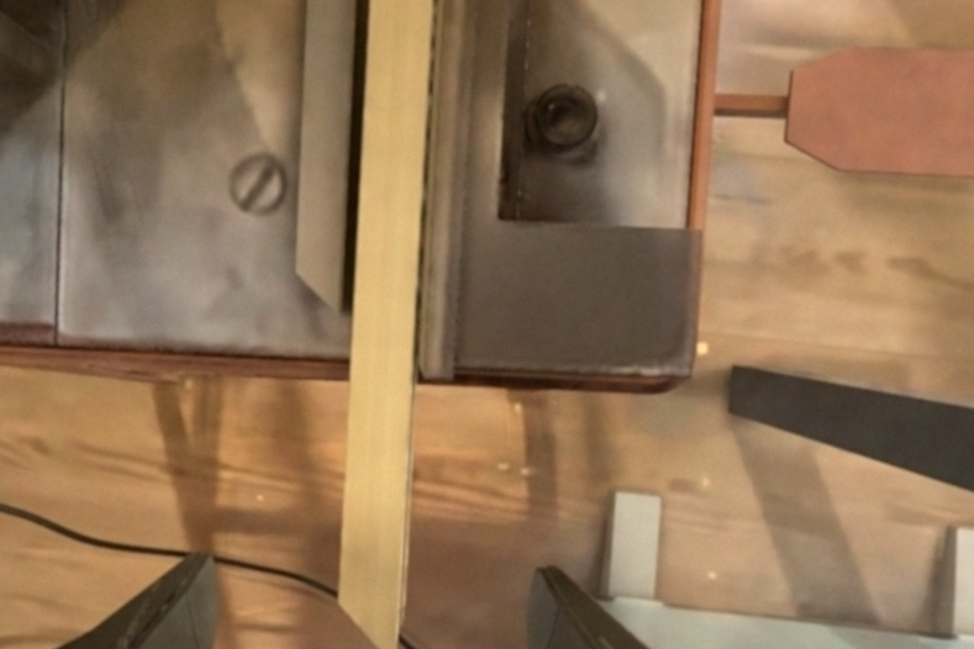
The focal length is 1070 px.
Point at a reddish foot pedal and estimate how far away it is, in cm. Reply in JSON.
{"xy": [836, 103], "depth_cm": 73.0}
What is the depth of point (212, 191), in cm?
22.8
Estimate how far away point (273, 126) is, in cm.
22.7
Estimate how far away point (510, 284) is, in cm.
19.0
